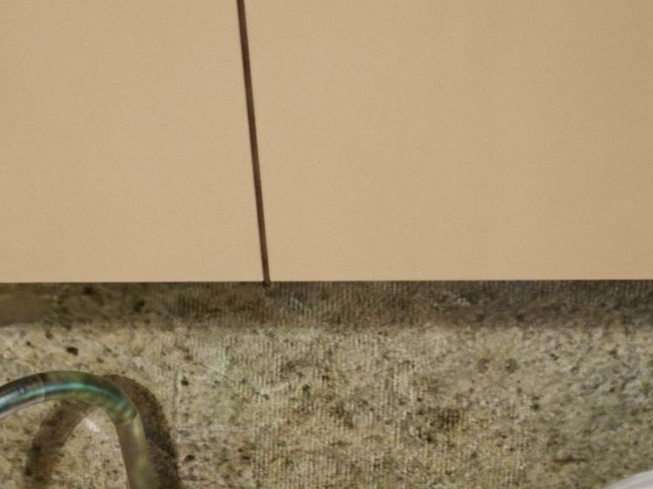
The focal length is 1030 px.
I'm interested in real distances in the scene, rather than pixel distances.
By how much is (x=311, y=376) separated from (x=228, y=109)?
1.678ft

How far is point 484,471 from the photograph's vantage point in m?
0.973

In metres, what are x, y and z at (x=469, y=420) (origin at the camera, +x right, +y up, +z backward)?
(0.131, -0.161, -0.937)

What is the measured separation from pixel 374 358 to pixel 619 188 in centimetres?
47.7

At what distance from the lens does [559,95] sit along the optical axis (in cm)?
42.6

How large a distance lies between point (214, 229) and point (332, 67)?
0.321ft

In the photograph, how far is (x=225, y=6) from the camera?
411mm

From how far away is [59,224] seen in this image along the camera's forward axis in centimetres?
47.4

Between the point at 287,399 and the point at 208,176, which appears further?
the point at 287,399

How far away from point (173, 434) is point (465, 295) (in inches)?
12.30

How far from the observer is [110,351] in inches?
35.88

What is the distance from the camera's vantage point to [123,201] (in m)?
0.465

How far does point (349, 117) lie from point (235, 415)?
56.2 centimetres

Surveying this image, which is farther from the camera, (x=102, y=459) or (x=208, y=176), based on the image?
(x=102, y=459)

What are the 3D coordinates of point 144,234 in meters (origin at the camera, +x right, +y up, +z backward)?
(-0.084, 0.005, -0.475)

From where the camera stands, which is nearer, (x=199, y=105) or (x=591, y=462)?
(x=199, y=105)

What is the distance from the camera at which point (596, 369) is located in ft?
2.942

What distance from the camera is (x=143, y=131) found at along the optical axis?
445 mm

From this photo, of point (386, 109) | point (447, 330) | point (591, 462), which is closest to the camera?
point (386, 109)

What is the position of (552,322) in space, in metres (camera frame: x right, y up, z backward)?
(0.191, -0.066, -0.870)

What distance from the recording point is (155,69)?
42.8 cm

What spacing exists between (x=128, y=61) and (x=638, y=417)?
65.8cm

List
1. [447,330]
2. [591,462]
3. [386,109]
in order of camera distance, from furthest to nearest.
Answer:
[591,462] → [447,330] → [386,109]
